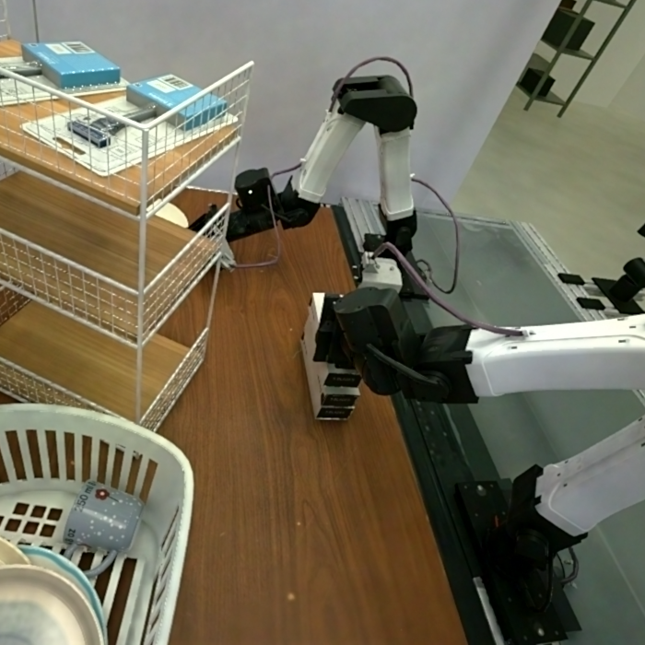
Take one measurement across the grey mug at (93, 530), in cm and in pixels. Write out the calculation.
Physical span ≈ 7.6 cm
Edge pixels: (67, 520), (132, 545)
Span in pixels = √((132 − 67)² + (545 − 520)²) = 70 px
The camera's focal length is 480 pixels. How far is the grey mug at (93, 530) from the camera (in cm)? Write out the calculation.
Depth = focal length × physical span ÷ span in pixels = 480 × 7.6 ÷ 70 = 52.1 cm
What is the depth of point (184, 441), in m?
0.69
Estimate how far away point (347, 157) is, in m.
1.22
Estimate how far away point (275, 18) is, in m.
0.99
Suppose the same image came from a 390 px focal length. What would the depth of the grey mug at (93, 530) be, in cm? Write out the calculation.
Depth = focal length × physical span ÷ span in pixels = 390 × 7.6 ÷ 70 = 42.3 cm
